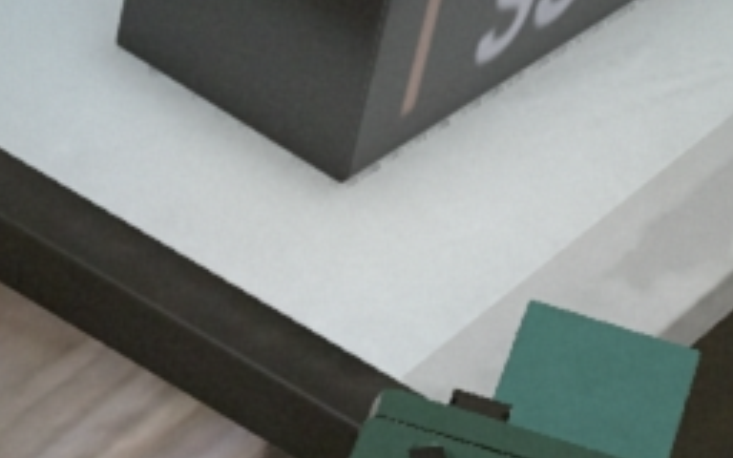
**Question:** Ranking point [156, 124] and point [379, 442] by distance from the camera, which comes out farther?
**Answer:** point [156, 124]

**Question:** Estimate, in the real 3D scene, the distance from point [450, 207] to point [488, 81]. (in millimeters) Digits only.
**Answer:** 30

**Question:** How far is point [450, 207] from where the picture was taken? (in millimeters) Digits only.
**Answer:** 650

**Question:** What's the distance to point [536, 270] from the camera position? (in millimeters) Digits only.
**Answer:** 641

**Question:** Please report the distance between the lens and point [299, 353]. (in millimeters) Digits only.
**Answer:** 615

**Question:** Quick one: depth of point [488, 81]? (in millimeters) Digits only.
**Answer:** 673

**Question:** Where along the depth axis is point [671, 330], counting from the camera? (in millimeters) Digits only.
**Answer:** 640

